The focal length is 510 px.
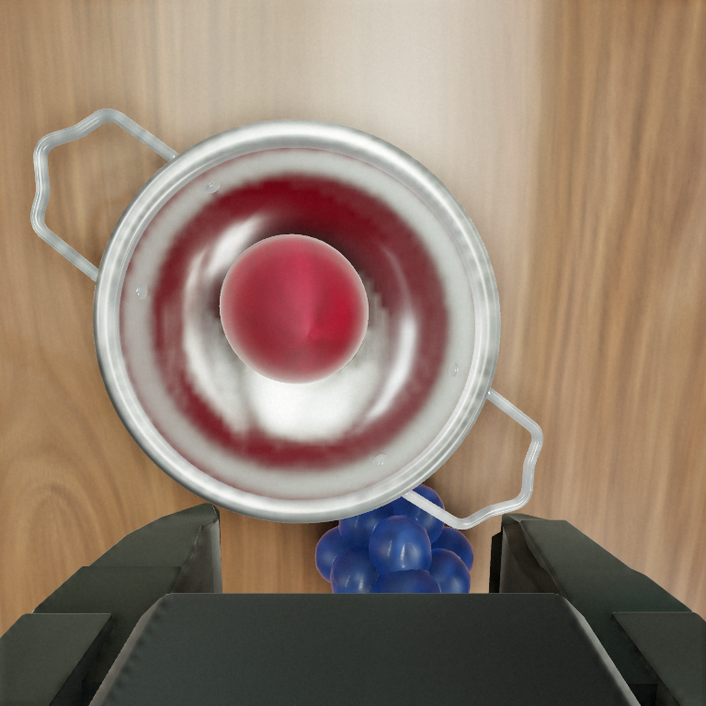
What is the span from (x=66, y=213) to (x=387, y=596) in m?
0.154

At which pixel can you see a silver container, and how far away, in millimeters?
(415, 305), 146 millimeters

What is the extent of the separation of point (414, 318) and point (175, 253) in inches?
2.69

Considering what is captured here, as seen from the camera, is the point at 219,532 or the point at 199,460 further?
the point at 199,460

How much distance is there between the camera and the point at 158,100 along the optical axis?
142mm

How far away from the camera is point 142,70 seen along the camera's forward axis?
0.461ft

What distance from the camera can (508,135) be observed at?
14.5 centimetres

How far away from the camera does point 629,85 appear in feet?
0.469

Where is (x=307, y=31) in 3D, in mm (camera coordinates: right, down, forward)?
(-13, -88, 139)

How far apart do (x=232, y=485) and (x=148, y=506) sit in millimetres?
48

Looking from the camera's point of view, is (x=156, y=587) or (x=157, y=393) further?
(x=157, y=393)

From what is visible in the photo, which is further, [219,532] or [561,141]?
[561,141]

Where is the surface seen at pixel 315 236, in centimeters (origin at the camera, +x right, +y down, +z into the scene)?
(-1.1, -3.3, 14.6)

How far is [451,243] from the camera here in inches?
4.85

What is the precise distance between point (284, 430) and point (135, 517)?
0.195ft

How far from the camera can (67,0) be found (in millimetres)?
137

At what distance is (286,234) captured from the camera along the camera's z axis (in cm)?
14.2

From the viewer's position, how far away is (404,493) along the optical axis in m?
0.132
